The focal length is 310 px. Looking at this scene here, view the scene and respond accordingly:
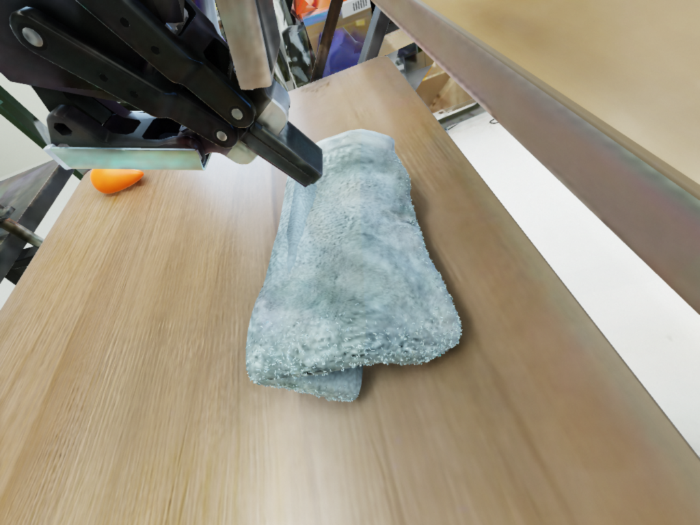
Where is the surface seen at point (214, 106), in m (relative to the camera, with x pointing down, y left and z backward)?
(-0.059, 0.051, -0.116)

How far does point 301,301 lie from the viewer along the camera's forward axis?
0.478ft

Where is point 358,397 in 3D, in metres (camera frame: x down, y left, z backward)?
(0.070, -0.004, -0.161)

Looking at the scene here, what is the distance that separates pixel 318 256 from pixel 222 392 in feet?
0.330

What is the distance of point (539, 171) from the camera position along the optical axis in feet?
3.737

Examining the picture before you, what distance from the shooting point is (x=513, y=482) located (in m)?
0.125

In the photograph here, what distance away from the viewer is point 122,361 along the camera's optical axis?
219mm

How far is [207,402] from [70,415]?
10.3 centimetres

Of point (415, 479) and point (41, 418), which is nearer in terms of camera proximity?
point (415, 479)

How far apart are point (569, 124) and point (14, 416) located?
344 mm

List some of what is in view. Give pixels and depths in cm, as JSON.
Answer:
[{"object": "light blue towel", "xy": [355, 311], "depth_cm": 13.6}]

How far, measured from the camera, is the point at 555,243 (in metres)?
0.955

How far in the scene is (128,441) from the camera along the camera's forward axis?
181mm

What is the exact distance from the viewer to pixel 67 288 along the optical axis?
289 millimetres

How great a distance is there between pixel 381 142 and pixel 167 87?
14.3 centimetres

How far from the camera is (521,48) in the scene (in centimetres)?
7.2

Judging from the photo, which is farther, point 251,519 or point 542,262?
point 542,262

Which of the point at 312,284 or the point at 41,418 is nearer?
the point at 312,284
